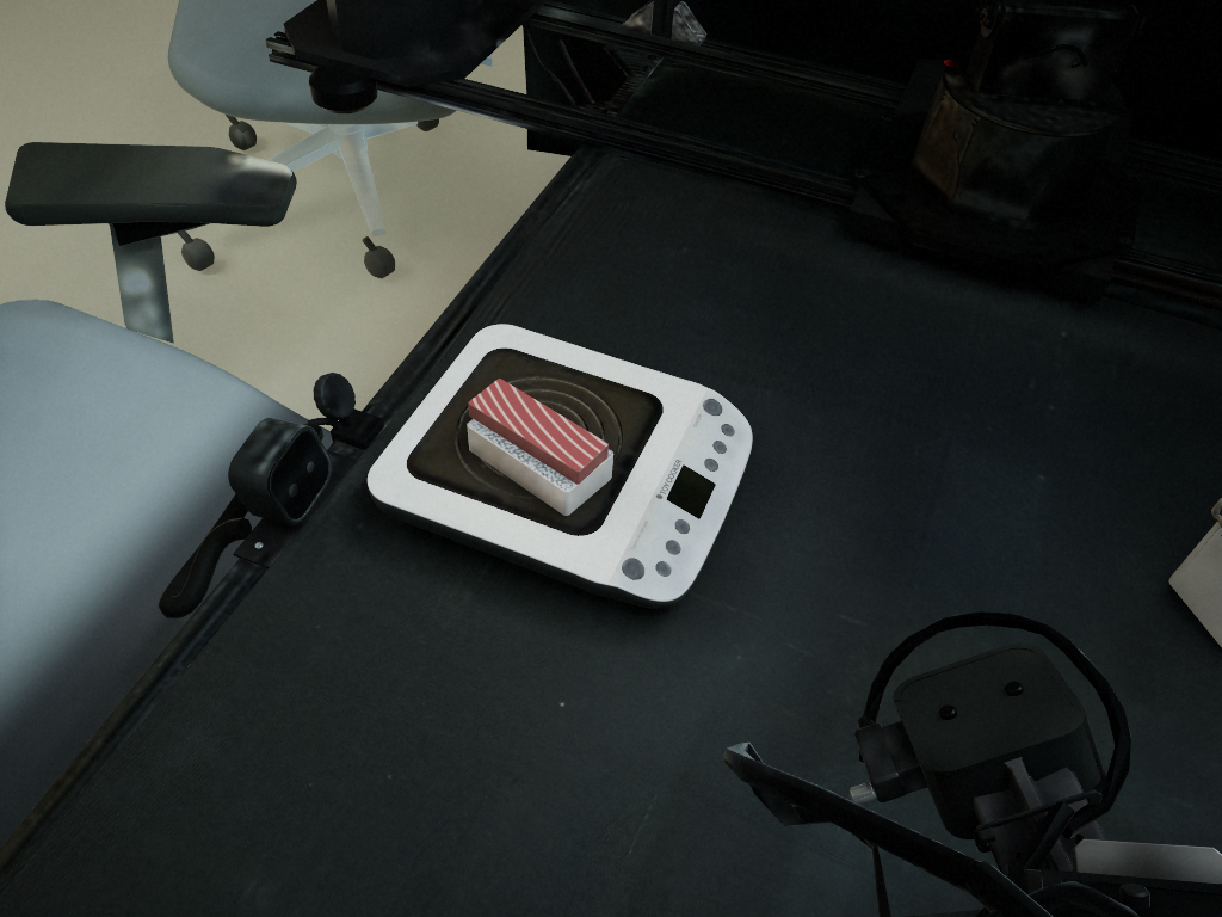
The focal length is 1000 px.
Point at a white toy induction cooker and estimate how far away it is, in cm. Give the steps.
Position in the image: (696, 482)
Endpoints: (421, 403), (725, 519)
Size in pixels = √((725 − 421)² + (519 − 403)²) = 325 px
Physical size ≈ 18.2 cm
Distance from the camera = focal length × physical size ÷ size in pixels = 1000 × 18.2 ÷ 325 = 56.0 cm
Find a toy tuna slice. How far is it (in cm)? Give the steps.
Position in the image: (508, 412)
Endpoints: (524, 451), (551, 408)
Size in pixels = √((551 − 524)² + (451 − 408)²) = 51 px
Physical size ≈ 2.7 cm
Distance from the camera = focal length × physical size ÷ size in pixels = 1000 × 2.7 ÷ 51 = 52.9 cm
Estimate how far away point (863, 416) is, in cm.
62.4
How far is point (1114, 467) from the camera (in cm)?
60.5
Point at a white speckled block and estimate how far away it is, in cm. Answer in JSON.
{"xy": [534, 478], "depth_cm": 51.2}
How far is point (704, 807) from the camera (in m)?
0.451
